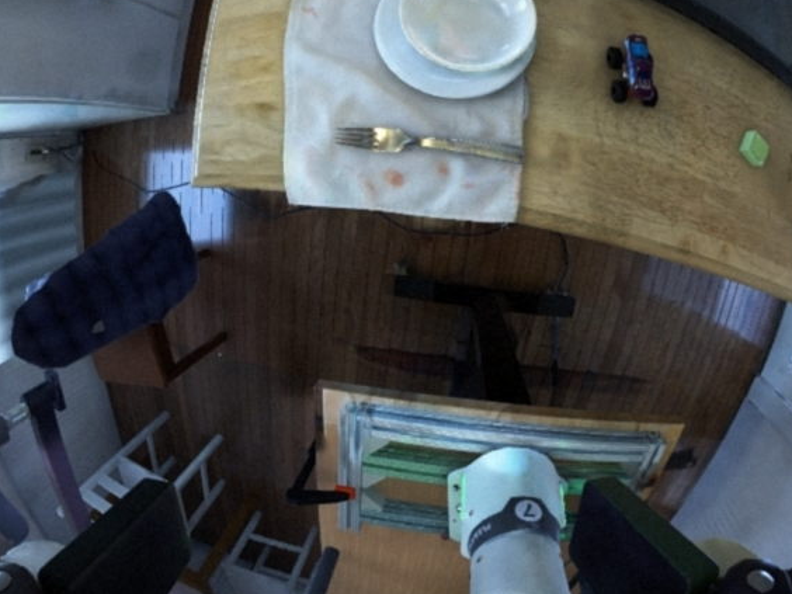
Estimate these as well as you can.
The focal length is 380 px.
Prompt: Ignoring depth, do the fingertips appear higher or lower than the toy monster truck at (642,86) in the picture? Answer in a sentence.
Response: The fingertips are lower in the picture.

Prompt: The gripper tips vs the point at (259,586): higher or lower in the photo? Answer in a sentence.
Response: In the photo, the gripper tips appear higher than the point at (259,586).

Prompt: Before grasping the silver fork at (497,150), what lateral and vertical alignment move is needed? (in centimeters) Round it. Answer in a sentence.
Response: The in-plane displacement between the gripper axis and the silver fork at (497,150) amounts to 12 centimetres right and 19 centimetres up.

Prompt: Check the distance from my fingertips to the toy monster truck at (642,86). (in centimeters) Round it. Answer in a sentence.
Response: The gap between the jaw tips and the toy monster truck at (642,86) is about 43 centimetres.

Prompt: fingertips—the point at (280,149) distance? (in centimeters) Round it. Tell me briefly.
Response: Distance from the fingertips to the point at (280,149): 43 centimetres.

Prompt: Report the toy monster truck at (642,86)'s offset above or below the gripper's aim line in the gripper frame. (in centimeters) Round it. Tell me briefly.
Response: Move the gripper 26 centimetres up.

